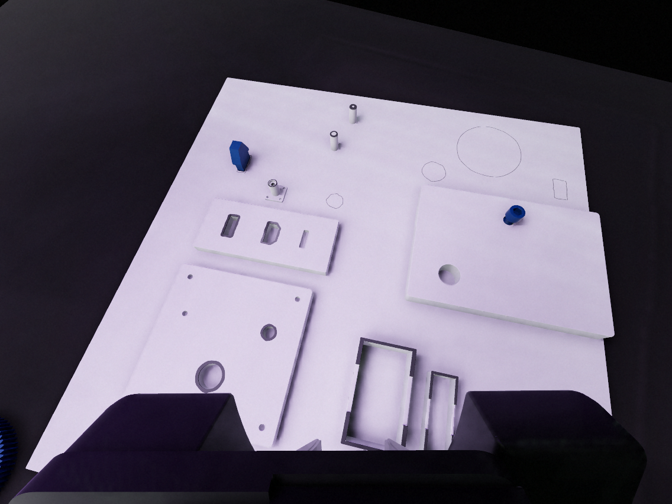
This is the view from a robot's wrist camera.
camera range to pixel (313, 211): 277 mm
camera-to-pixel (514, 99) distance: 334 mm
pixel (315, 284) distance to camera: 249 mm
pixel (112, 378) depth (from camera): 225 mm
